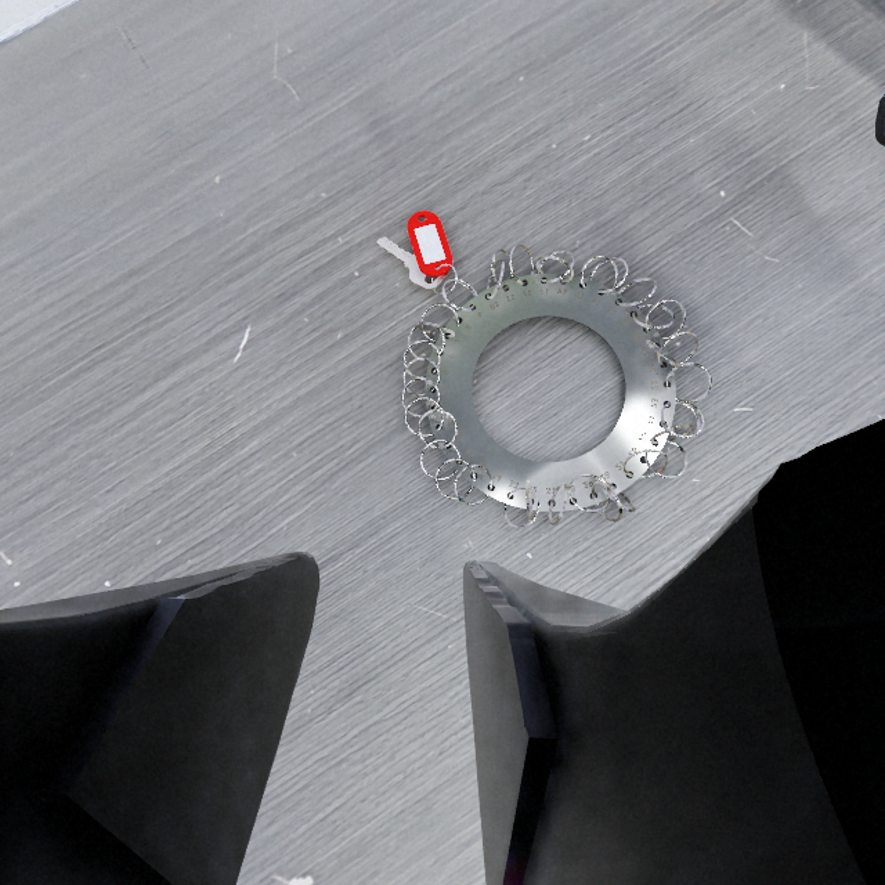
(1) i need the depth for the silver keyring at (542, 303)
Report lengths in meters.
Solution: In camera coordinates, the silver keyring has a depth of 0.294 m.
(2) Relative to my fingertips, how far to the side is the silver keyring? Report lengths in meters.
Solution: To be in line with the silver keyring, the fingertips should slide 0.071 m to the right.
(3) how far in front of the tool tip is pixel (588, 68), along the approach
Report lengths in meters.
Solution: Ignoring sideways offset, pixel (588, 68) is ahead of the fingertips along the gripper's axis by 0.341 m.
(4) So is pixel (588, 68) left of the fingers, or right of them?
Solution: To bring the tool in line with pixel (588, 68), nudge it right.
